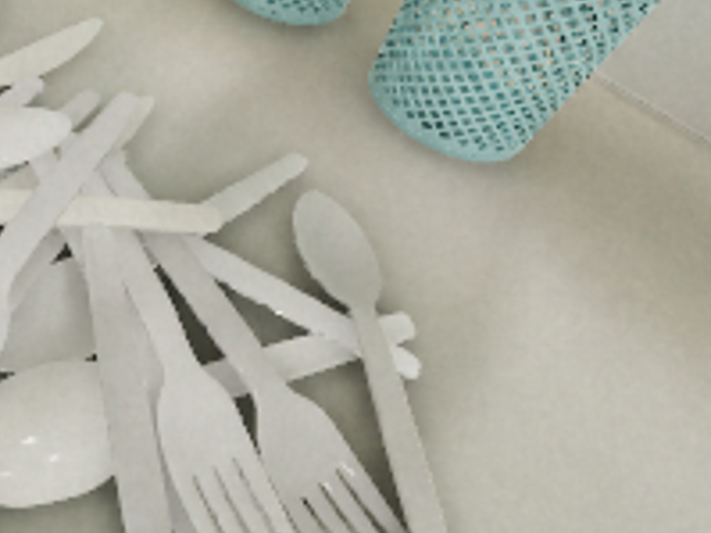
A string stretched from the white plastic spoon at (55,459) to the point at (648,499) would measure 17.9 centimetres.
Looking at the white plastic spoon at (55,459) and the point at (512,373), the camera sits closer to the white plastic spoon at (55,459).
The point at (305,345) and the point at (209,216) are 5.1 centimetres apart.
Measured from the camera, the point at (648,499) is 22.6 centimetres away.
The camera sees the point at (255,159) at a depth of 24.0 centimetres.
